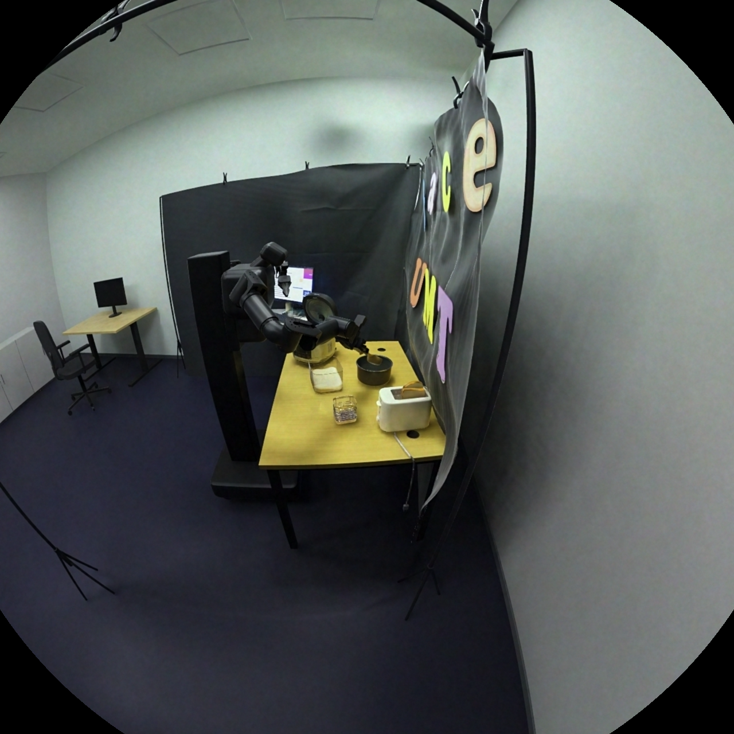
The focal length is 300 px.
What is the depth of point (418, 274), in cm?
183.0
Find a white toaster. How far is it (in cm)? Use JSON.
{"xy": [396, 418], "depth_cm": 126.7}
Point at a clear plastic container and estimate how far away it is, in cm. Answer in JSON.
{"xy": [334, 378], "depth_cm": 155.1}
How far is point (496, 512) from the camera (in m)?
1.513
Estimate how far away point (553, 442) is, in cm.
106.3
